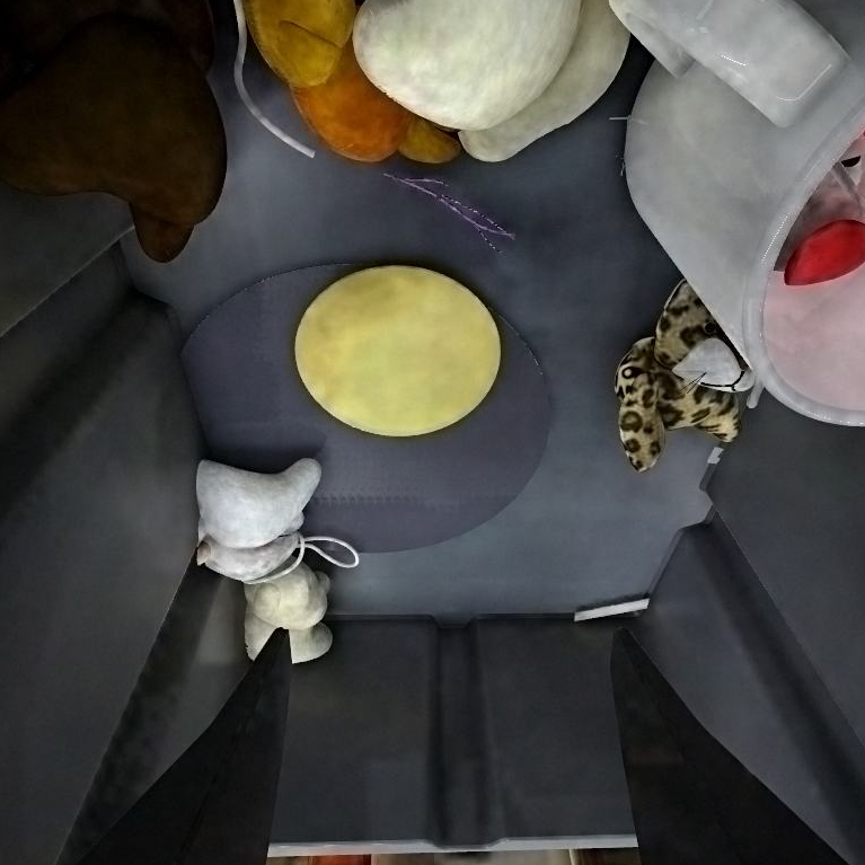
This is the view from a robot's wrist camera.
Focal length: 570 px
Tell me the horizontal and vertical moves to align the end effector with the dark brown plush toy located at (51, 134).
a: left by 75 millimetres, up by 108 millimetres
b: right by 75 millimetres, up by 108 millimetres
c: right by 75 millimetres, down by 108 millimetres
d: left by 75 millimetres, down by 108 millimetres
a: left by 75 millimetres, up by 108 millimetres
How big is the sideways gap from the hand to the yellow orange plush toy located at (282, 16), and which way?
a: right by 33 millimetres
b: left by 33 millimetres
b: left by 33 millimetres
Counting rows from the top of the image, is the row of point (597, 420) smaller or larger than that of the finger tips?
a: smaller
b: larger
a: smaller
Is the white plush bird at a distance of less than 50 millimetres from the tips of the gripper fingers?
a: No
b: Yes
a: No
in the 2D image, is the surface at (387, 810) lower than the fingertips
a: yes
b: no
a: yes
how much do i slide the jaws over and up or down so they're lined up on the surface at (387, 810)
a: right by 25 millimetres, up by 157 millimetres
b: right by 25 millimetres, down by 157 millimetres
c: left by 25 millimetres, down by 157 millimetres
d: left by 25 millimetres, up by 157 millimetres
c: left by 25 millimetres, down by 157 millimetres
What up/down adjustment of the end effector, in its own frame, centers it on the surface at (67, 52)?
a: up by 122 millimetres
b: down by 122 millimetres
a: up by 122 millimetres
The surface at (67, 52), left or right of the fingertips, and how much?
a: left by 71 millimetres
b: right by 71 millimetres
a: left by 71 millimetres
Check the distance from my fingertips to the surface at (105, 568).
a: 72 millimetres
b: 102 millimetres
b: 102 millimetres
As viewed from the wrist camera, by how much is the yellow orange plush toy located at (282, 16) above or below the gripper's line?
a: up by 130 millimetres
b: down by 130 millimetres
a: up by 130 millimetres
